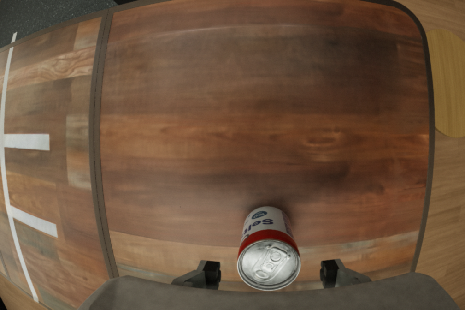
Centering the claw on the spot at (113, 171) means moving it 20 centimetres left and 6 centimetres up.
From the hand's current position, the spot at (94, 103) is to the left.
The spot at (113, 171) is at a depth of 25 centimetres.
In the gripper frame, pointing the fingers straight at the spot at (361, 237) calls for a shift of 12 centimetres right and 3 centimetres down.
